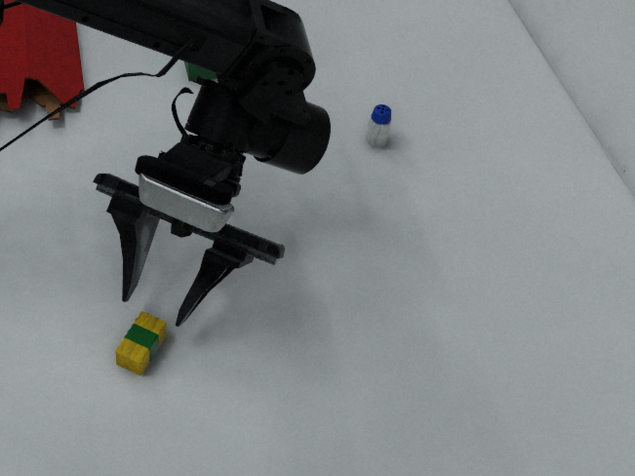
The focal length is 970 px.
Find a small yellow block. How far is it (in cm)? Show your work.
Location: (131, 359)
Endpoints: (124, 368), (156, 318)
Size in the image = √((156 − 124)² + (368 − 318)²) = 59 px
Real size ≈ 4.9 cm
Distance from the camera = focal length × real size / size in the image = 970 × 4.9 / 59 = 80.6 cm
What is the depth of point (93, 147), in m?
1.00
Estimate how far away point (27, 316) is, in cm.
85.4
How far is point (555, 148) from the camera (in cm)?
102.2
